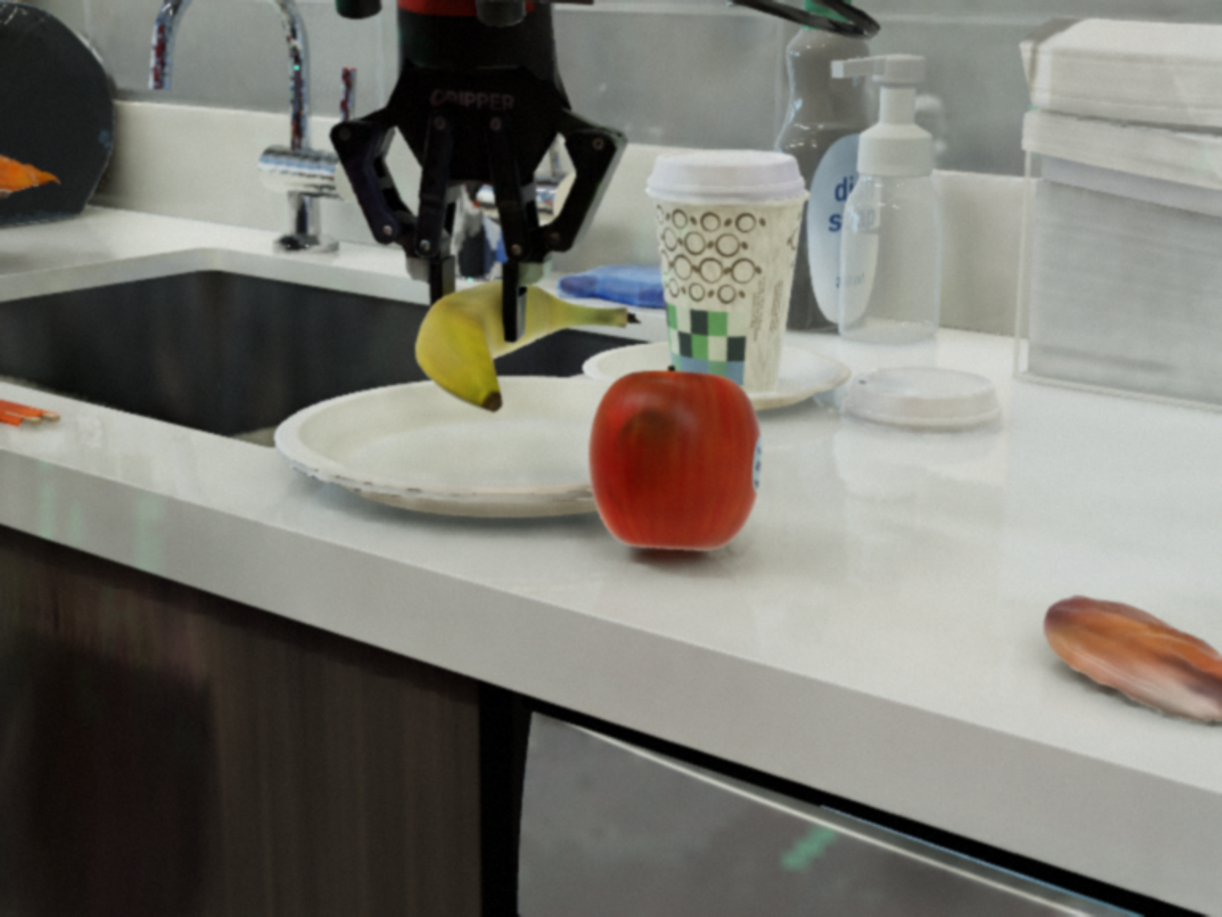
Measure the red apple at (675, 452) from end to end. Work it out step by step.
True size ≈ 7.2 cm
Edge pixels: (675, 369), (675, 549)
Size in the image = 549 - 369 = 180 px
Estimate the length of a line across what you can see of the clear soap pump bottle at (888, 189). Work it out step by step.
True size ≈ 18.0 cm
Edge pixels: (885, 55), (892, 343)
Size in the image = √((892 - 885)² + (343 - 55)²) = 288 px
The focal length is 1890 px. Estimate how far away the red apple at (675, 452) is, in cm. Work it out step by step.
Distance = focal length × true size / size in the image = 1890 × 7.2 / 180 = 75.6 cm
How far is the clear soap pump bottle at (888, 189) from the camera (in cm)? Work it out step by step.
Distance = focal length × true size / size in the image = 1890 × 18.0 / 288 = 118.1 cm
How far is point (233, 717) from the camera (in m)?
0.89
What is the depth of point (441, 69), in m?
0.85
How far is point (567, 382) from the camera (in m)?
1.00
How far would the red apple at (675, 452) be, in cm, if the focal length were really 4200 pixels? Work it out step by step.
Distance = focal length × true size / size in the image = 4200 × 7.2 / 180 = 168.0 cm
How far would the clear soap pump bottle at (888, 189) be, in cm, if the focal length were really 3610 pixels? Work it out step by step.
Distance = focal length × true size / size in the image = 3610 × 18.0 / 288 = 225.6 cm
